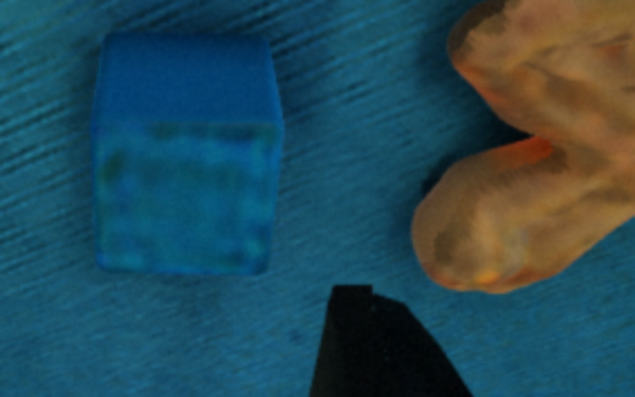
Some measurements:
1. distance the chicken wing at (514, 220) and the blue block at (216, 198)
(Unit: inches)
Around 2.2 inches.
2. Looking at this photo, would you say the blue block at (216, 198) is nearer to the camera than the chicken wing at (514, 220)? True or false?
True.
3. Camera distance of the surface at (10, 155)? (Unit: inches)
Roughly 6.3 inches.
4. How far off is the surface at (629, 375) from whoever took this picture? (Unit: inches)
8.4 inches, roughly.
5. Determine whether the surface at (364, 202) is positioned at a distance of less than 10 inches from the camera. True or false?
True.
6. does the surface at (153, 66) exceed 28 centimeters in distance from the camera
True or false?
False.
